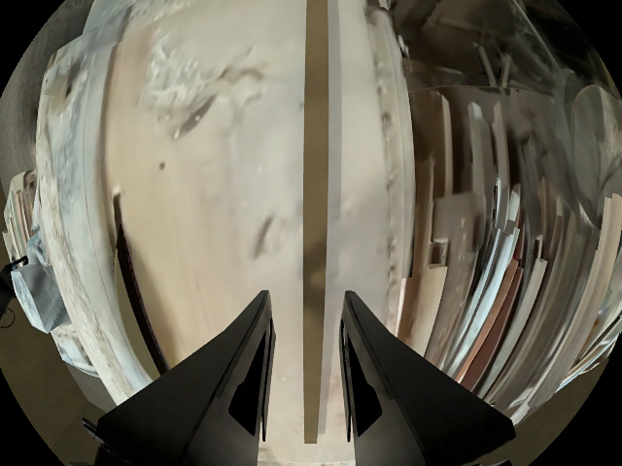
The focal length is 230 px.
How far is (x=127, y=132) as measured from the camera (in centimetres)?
10.3

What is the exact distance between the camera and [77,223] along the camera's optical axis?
0.333ft

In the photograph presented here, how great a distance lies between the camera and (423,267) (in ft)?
0.74

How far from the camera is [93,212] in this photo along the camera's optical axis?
0.10 m

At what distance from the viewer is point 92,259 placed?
0.351 ft

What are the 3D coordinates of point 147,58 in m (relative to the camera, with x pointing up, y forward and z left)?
(0.111, 0.092, 0.104)

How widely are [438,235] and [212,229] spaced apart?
0.714 feet

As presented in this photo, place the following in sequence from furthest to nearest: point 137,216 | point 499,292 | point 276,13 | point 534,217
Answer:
point 534,217 → point 499,292 → point 137,216 → point 276,13

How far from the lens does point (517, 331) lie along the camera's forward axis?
210mm

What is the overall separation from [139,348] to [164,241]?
81 mm

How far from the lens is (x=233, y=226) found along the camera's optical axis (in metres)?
0.12

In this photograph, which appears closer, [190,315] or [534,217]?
[190,315]

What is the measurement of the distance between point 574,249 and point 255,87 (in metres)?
0.37

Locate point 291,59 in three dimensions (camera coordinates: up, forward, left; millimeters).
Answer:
(89, 97, 10)

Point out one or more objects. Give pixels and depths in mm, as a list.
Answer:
- brown thin wooden strip (311,177): 101 mm

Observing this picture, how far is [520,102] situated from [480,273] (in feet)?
1.19

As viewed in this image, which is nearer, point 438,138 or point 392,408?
point 392,408

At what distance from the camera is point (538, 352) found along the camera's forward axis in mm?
188
